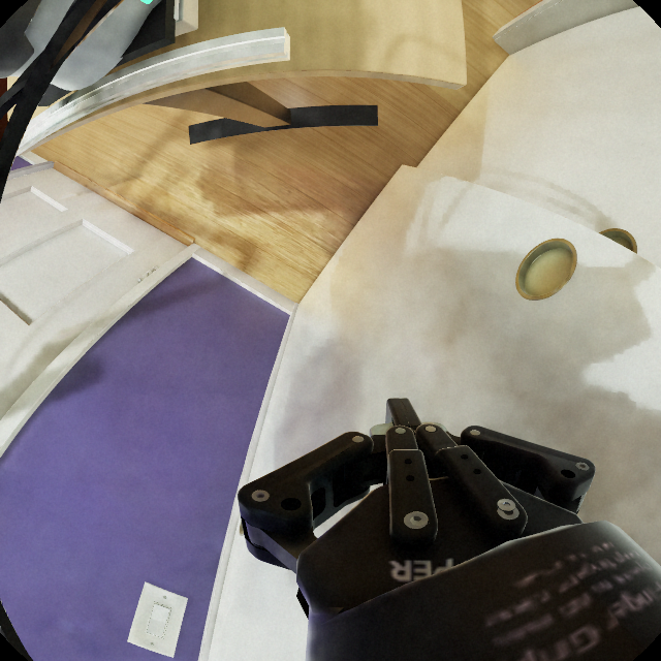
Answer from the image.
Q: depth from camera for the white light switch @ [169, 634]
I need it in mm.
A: 276 millimetres.
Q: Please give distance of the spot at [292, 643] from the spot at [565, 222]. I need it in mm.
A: 457 millimetres.
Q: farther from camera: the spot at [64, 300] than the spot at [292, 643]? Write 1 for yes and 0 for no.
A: 1
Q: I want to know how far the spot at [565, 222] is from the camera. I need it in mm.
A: 194 millimetres.
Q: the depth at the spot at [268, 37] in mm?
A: 163 millimetres.
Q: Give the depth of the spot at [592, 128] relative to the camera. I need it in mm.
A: 236 millimetres.
